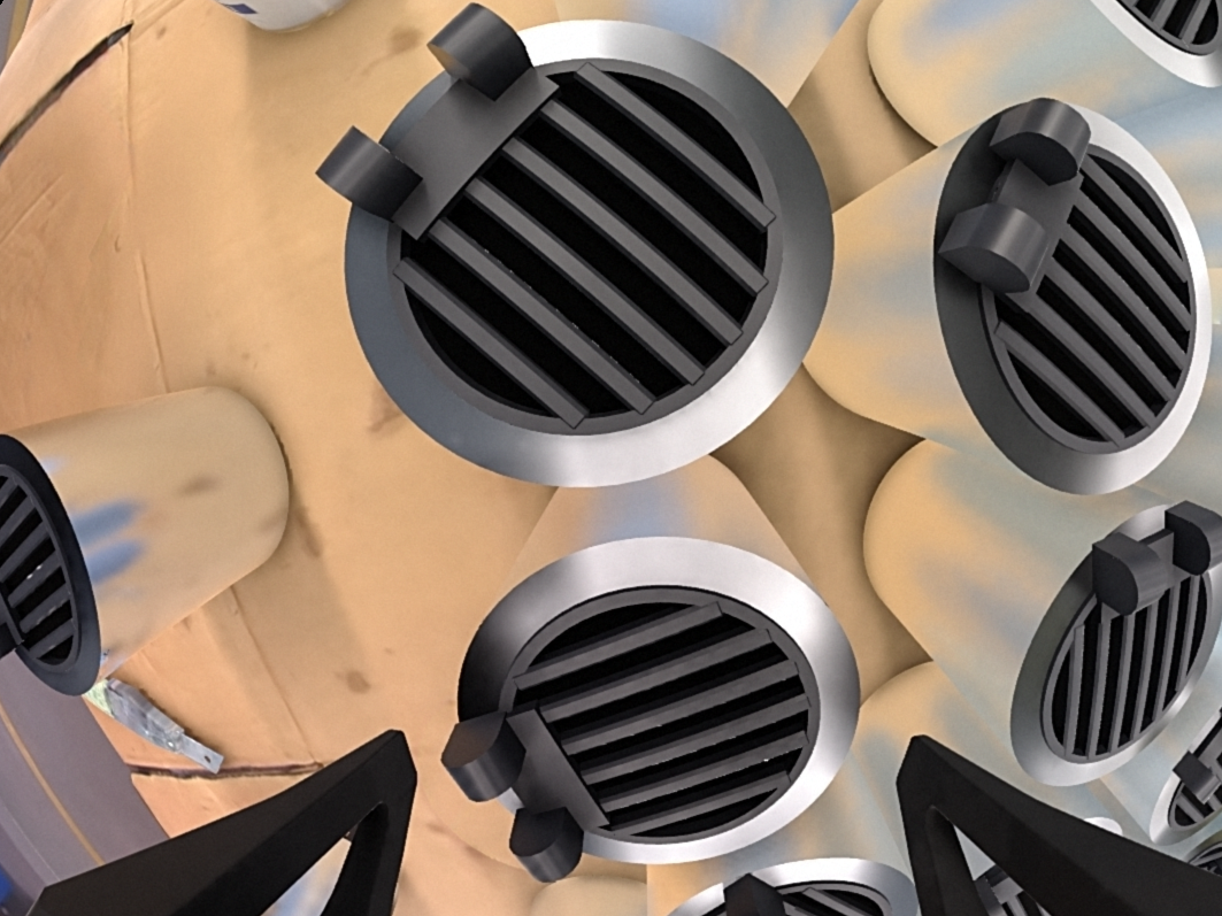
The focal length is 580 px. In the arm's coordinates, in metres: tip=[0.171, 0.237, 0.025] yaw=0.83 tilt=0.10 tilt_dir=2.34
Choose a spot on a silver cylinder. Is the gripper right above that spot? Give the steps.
Silver cylinder: at (615, 741)
Spot straight below the gripper: (657, 733)
Error right in the image ≈ -0.009 m
Error up in the image ≈ -0.002 m
Image right, in the arm's axes = (cos(yaw), sin(yaw)) = (cos(0.83), sin(0.83)) = (0.675, 0.738)
Image up, in the arm's axes = (-sin(yaw), cos(yaw)) = (-0.738, 0.675)
Move = error right · image right + error up · image up = -0.009 · (0.675, 0.738) + (-0.002) · (-0.738, 0.675) = (-0.005, -0.008) m
Target = tip + move = (0.171, 0.237) + (-0.005, -0.008) = (0.166, 0.229) m
Length of the move = √((-0.005)² + (-0.008)²) = 0.009 m
Lined up (within 0.02 m)? 0.009 < 0.02, so yes
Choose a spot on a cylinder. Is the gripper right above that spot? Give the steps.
Cylinder: at (77, 514)
Spot straight below the gripper: (657, 733)
Error right in the image ≈ -0.150 m
Error up in the image ≈ 0.047 m
Image right, in the arm's axes = (cos(yaw), sin(yaw)) = (cos(0.83), sin(0.83)) = (0.675, 0.738)
Image up, in the arm's axes = (-sin(yaw), cos(yaw)) = (-0.738, 0.675)
Move = error right · image right + error up · image up = -0.150 · (0.675, 0.738) + 0.047 · (-0.738, 0.675) = (-0.136, -0.079) m
Target = tip + move = (0.171, 0.237) + (-0.136, -0.079) = (0.035, 0.158) m
Length of the move = √((-0.136)² + (-0.079)²) = 0.157 m
Lined up (within 0.02 m)? 0.157 ≥ 0.02, so no
